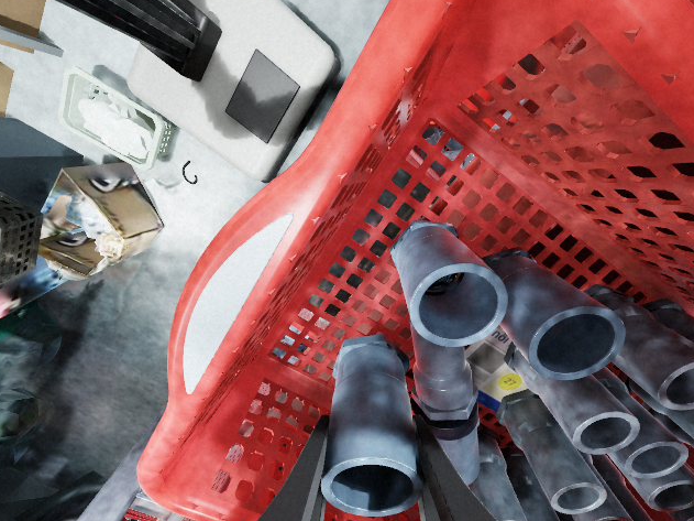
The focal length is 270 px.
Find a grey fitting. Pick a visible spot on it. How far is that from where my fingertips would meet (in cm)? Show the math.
Where the fingertips would meet: pixel (370, 424), depth ≈ 10.9 cm
Grey fitting: pixel (439, 284), depth ≈ 13.5 cm
Forward = object depth - fingertip depth = 13.5 - 10.9 = 2.6 cm
Right of the fingertips ≈ 3.6 cm
Down from the fingertips ≈ -5.5 cm
Straight-line distance = √(forward² + right² + down²) = √(2.6² + 3.6² + (-5.5)²) = 7.1 cm
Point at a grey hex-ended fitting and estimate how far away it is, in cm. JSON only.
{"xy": [368, 436], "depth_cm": 8.7}
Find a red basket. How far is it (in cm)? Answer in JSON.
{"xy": [296, 221], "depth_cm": 6.2}
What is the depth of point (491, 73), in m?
0.080
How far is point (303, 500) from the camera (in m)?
0.068
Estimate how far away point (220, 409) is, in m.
0.139
